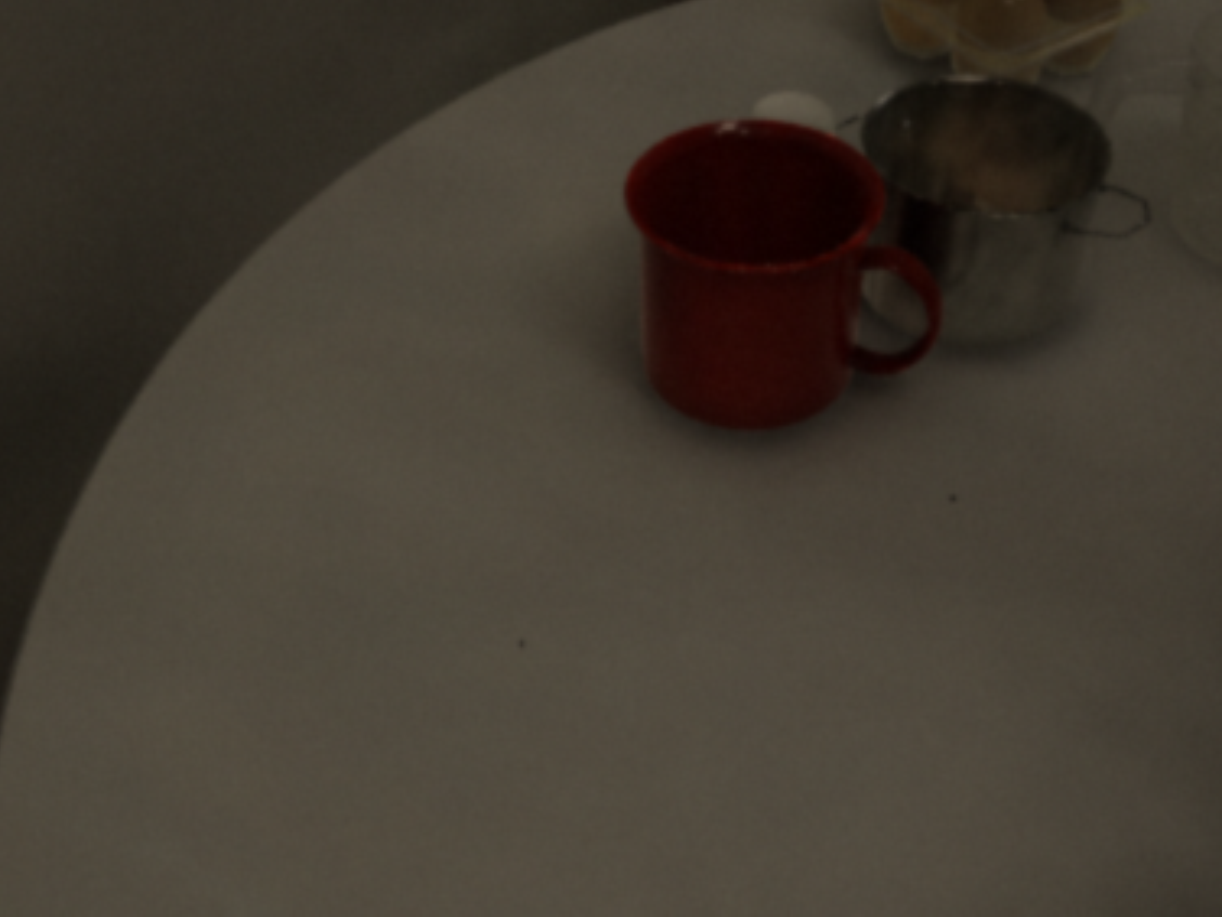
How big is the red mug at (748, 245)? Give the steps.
Real span ≈ 11.3 cm
Edges: (689, 130), (831, 405)
Span in the image = √((831 - 689)² + (405 - 130)²) = 309 px
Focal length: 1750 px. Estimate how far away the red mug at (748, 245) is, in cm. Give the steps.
Distance = focal length × real span / span in the image = 1750 × 11.3 / 309 = 64.0 cm
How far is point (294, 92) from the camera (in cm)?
98.1
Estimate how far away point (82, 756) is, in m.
0.518
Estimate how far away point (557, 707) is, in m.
0.537
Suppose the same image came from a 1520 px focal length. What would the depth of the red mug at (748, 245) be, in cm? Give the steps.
Distance = focal length × real span / span in the image = 1520 × 11.3 / 309 = 55.6 cm
